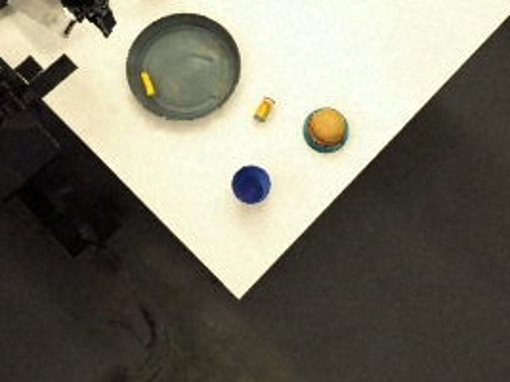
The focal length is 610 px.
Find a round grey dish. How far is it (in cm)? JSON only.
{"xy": [165, 48], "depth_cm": 136.0}
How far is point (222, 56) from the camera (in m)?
1.35
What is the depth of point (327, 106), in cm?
132.1
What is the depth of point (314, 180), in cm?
127.9
